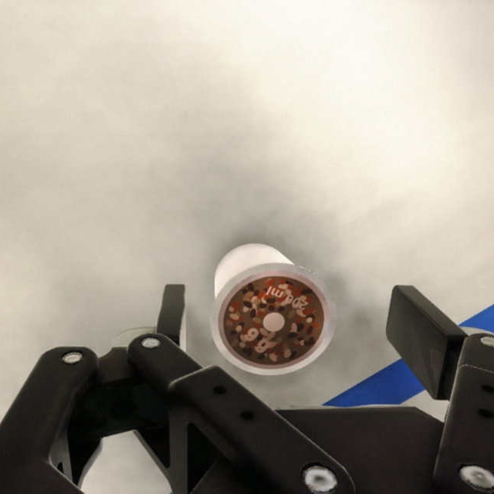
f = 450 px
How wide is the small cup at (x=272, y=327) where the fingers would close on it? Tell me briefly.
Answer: The real-world width of the small cup at (x=272, y=327) is close to 5.0 centimetres.
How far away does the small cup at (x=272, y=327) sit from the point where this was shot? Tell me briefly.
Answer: The small cup at (x=272, y=327) is at a depth of 16.6 centimetres.
